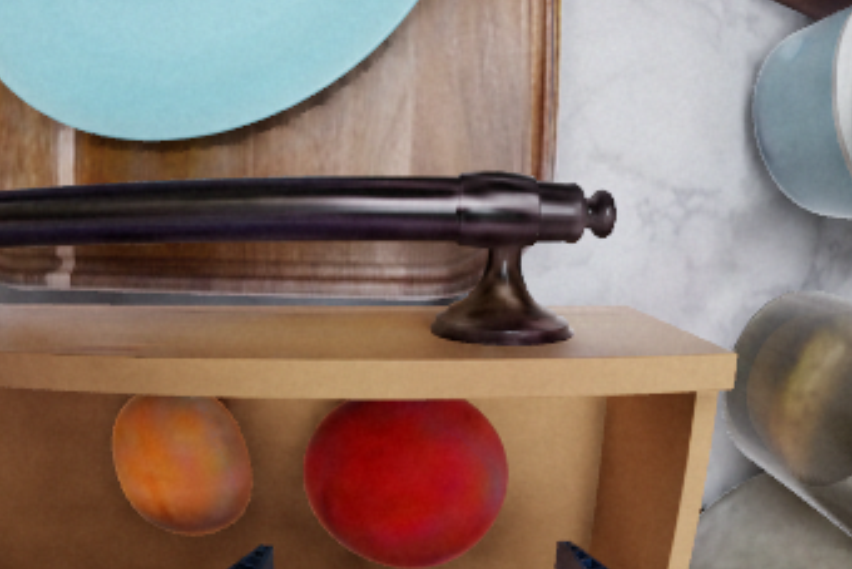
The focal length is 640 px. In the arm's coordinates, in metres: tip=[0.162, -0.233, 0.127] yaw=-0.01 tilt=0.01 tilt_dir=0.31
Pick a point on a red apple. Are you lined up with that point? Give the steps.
Red apple: pixel (399, 472)
Going straight down, the gripper lands at: (412, 500)
Offset right in the image ≈ -0.004 m
Offset up in the image ≈ 0.011 m
Image right, in the arm's axes = (cos(yaw), sin(yaw)) = (cos(-0.01), sin(-0.01)) = (1.000, -0.010)
Image up, in the arm's axes = (-sin(yaw), cos(yaw)) = (0.010, 1.000)
Move = offset right × image right + offset up × image up = -0.004 × (1.000, -0.010) + 0.011 × (0.010, 1.000) = (-0.004, 0.011) m
Goal = tip + move = (0.162, -0.233) + (-0.004, 0.011) = (0.158, -0.222) m
Length of the move = √((-0.004)² + 0.011²) = 0.012 m
Lined up (within 0.02 m)? 0.012 < 0.02, so yes
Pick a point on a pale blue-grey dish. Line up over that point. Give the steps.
Pale blue-grey dish: pixel (793, 159)
Going straight down, the gripper lands at: (412, 500)
Offset right in the image ≈ 0.183 m
Offset up in the image ≈ 0.134 m
Image right, in the arm's axes = (cos(yaw), sin(yaw)) = (cos(-0.01), sin(-0.01)) = (1.000, -0.010)
Image up, in the arm's axes = (-sin(yaw), cos(yaw)) = (0.010, 1.000)
Move = offset right × image right + offset up × image up = 0.183 × (1.000, -0.010) + 0.134 × (0.010, 1.000) = (0.184, 0.132) m
Goal = tip + move = (0.162, -0.233) + (0.184, 0.132) = (0.346, -0.101) m
Length of the move = √(0.184² + 0.132²) = 0.226 m
Lined up before moving (within 0.02 m)? 0.226 ≥ 0.02, so no
